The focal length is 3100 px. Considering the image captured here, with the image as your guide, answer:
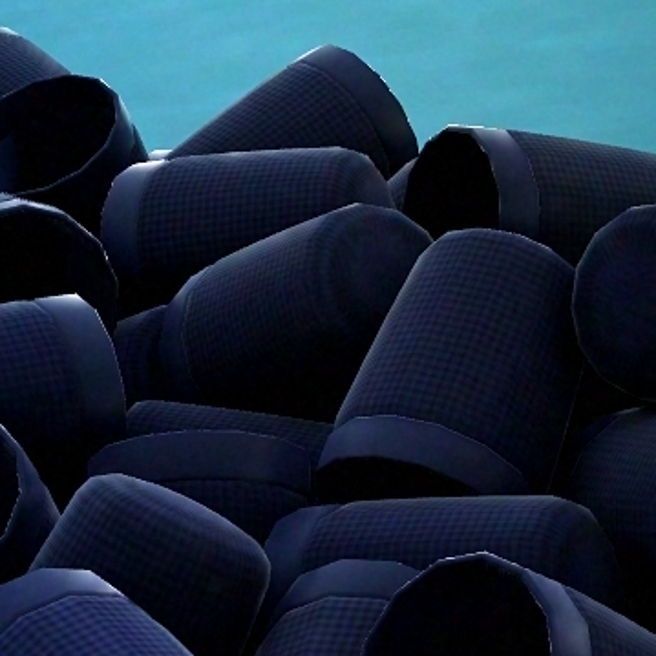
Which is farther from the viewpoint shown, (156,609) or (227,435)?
(227,435)

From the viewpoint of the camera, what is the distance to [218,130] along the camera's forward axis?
0.62 meters

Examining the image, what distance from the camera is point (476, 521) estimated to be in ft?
1.51

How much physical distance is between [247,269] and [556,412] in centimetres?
6.8

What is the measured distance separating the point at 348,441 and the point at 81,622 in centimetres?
8.7

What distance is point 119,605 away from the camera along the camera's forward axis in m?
0.42

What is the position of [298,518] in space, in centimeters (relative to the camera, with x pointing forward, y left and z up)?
(47.9, 0.5, -2.9)

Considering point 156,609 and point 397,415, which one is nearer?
point 156,609

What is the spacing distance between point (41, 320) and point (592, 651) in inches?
5.48

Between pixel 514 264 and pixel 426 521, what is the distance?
0.174 feet

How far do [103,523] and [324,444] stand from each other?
81mm

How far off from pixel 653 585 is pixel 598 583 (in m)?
0.01

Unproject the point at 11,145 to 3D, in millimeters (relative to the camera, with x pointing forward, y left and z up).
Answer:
(648, 66, 38)

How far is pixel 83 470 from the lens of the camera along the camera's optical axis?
0.51 meters

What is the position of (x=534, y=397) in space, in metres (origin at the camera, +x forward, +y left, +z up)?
(0.489, -0.033, -0.011)

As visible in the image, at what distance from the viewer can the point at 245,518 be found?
1.574ft

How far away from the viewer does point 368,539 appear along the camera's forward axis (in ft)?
1.53

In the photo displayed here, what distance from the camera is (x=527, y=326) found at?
0.49 meters

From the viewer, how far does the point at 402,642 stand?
421 mm

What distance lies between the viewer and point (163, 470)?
1.579ft
